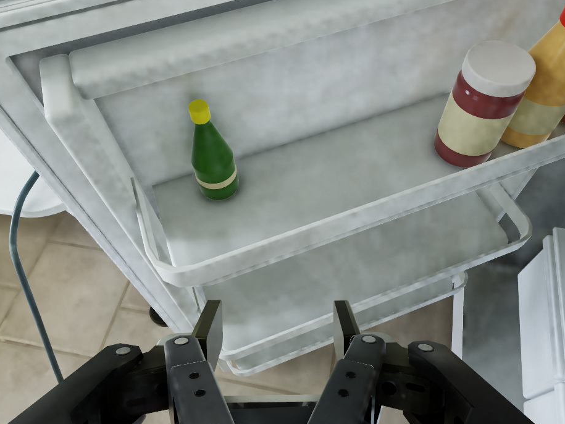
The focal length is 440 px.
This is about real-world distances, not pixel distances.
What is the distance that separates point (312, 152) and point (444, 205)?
1.311 ft

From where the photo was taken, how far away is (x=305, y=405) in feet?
0.432

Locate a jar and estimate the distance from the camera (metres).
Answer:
[466,140], 0.464 metres

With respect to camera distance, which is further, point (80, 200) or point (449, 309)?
point (449, 309)

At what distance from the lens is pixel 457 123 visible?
0.457 meters

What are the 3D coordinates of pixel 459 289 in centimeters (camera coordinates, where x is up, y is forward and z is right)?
(-17.0, 97.0, 38.9)

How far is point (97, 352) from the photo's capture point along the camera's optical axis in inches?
46.94

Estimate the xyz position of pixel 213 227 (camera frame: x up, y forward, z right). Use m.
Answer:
(-0.017, 0.475, -0.073)

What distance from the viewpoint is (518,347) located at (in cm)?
104.2

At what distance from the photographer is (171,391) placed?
0.133 meters

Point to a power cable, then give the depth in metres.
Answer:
(13, 233), 0.550 metres

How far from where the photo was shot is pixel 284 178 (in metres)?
0.505

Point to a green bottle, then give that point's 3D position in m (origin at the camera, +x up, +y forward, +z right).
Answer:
(217, 181), at (0.032, 0.460, -0.067)

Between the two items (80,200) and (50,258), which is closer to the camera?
(80,200)

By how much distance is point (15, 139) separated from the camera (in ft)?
1.227

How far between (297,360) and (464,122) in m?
0.869

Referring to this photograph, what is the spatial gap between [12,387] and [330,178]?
43.42 inches

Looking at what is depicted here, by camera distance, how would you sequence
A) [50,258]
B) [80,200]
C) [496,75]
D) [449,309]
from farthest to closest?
[50,258], [449,309], [80,200], [496,75]

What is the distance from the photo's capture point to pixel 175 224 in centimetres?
47.9

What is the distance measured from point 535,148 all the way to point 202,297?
586mm
